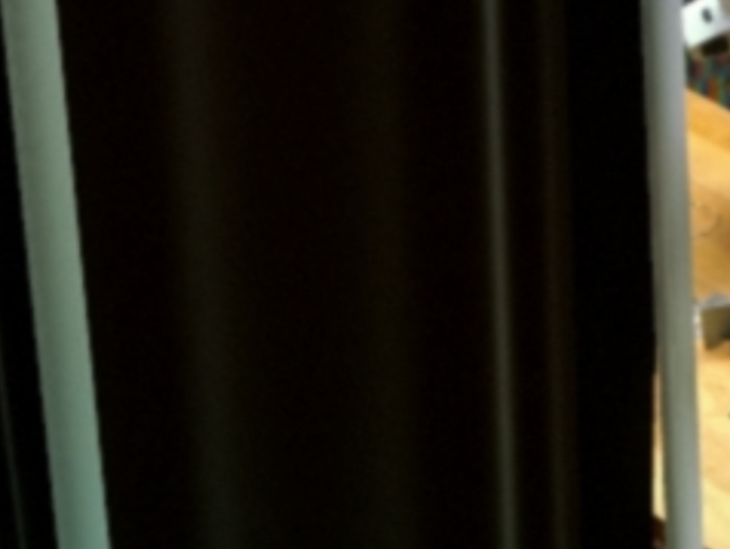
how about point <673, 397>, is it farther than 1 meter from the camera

Yep

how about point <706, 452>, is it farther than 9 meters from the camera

Nope

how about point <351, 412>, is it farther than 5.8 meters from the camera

Nope

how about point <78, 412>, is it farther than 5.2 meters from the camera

Nope

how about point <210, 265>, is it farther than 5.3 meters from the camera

Nope

